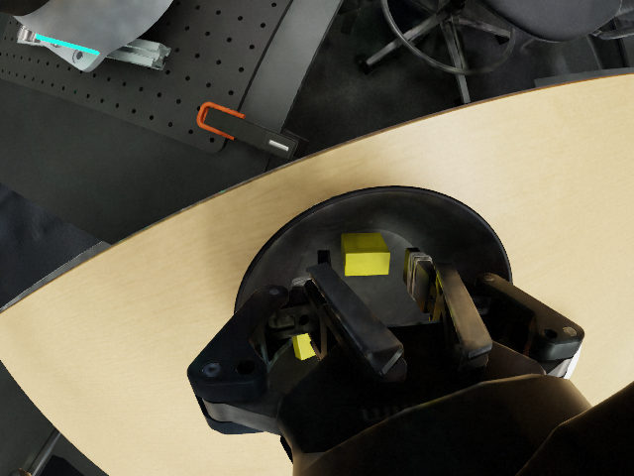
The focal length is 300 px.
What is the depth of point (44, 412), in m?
0.32
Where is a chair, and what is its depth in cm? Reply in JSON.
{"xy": [546, 21], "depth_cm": 29.0}
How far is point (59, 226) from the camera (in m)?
1.25
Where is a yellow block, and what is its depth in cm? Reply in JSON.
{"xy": [371, 254], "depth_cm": 17.5}
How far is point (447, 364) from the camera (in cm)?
7.5
